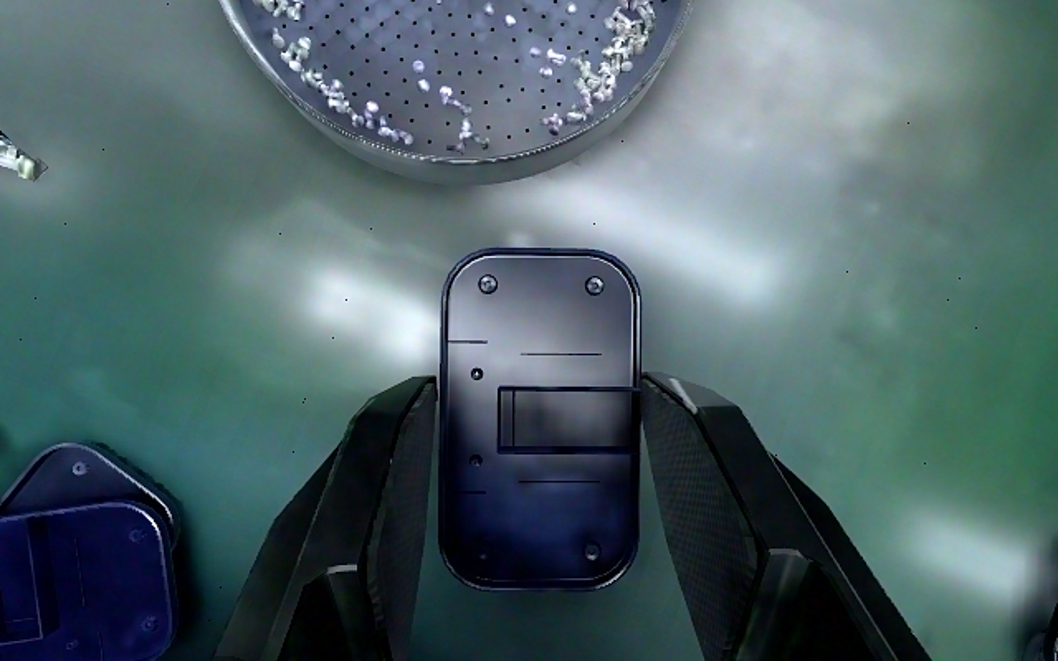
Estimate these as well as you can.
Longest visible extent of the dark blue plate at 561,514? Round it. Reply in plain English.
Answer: My estimate is 7 cm.
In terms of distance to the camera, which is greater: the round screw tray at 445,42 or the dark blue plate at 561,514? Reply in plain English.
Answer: Probably the round screw tray.
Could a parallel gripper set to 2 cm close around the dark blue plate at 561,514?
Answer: No
